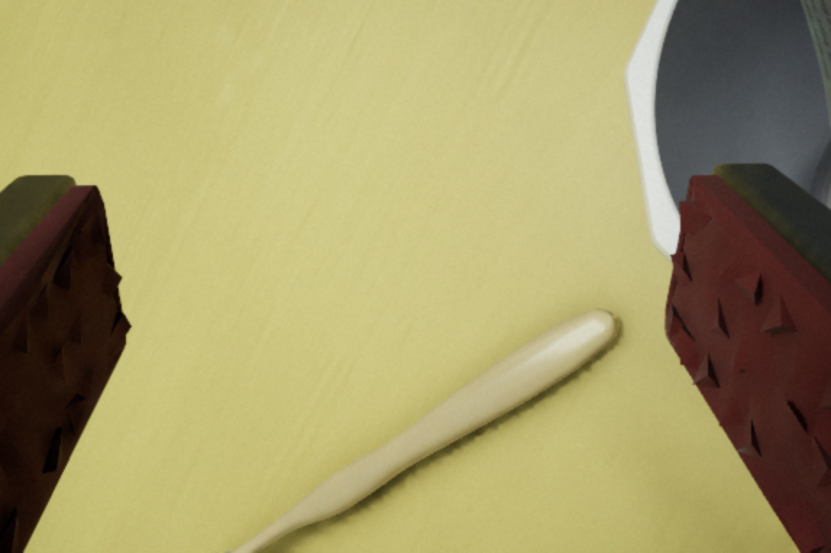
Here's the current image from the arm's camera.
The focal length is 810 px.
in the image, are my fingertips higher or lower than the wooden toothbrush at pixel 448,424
Higher
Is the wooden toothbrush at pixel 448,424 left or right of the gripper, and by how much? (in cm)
Right 2cm
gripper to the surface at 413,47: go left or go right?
Right
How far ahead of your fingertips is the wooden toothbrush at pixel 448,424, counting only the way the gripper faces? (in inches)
5in
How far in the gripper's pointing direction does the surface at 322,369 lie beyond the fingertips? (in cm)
18cm
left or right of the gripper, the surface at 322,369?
Left
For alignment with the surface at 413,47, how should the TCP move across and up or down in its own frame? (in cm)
Right 1cm, down 3cm
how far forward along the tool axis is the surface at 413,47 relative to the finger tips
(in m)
0.22m
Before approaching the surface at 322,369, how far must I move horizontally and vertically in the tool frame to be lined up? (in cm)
Left 2cm, down 14cm
